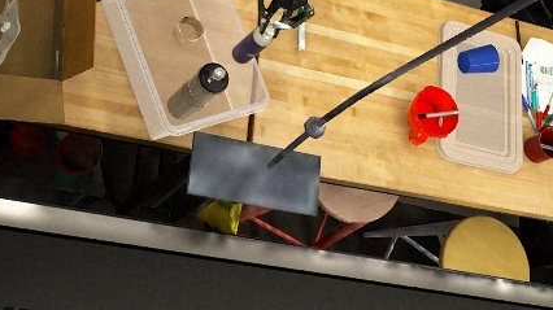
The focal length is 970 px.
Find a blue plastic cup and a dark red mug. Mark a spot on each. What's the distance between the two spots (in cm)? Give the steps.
Blue plastic cup: pixel (475, 57), depth ~ 269.8 cm
Dark red mug: pixel (544, 135), depth ~ 277.7 cm
Gap in the image plane ~ 30.4 cm
Depth gap = 277.7 - 269.8 = 7.9 cm
Straight-line distance = sqrt(gap in the image plane**2 + depth gap**2) = sqrt(30.4**2 + 7.9**2) = 31.4 cm
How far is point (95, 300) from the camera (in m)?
1.969
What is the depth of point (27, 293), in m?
1.934
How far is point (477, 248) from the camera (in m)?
2.995
